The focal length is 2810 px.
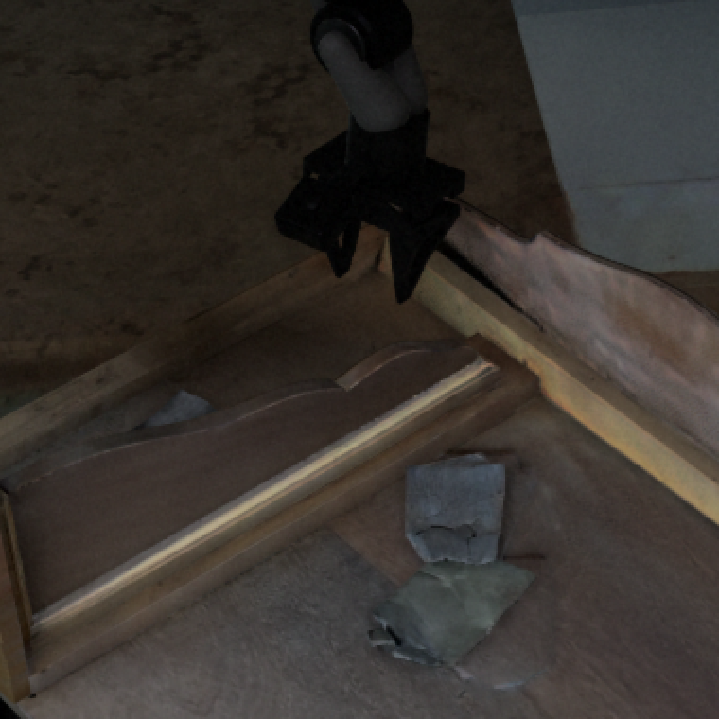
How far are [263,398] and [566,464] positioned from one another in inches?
9.47

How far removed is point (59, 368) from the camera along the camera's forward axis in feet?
10.94

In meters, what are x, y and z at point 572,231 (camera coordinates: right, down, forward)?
(0.260, -0.156, 3.447)

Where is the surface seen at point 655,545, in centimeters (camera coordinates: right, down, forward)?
(20.7, 13.0, 198.8)

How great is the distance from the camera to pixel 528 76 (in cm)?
370.3

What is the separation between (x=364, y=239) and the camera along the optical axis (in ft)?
7.33

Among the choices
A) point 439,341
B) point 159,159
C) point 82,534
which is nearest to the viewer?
point 82,534

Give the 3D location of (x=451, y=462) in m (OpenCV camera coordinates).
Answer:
(0.066, 0.075, 2.052)

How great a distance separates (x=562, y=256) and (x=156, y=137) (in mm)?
1651

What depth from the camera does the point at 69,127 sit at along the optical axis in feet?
11.97

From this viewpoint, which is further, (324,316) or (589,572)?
(324,316)

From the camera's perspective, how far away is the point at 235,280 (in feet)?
11.14

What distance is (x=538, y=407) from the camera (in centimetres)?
210.3

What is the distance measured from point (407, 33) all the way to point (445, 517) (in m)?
0.34

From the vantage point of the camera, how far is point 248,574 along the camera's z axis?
1982 mm

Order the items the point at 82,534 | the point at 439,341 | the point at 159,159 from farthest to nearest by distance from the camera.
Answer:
the point at 159,159, the point at 439,341, the point at 82,534

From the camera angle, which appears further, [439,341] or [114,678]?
[439,341]

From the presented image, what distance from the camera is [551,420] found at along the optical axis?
2091 millimetres

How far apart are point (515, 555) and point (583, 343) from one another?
181mm

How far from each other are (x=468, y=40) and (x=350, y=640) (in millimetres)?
1948

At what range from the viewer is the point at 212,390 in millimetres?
2128

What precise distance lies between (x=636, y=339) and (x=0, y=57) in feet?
6.33

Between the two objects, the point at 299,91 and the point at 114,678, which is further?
the point at 299,91
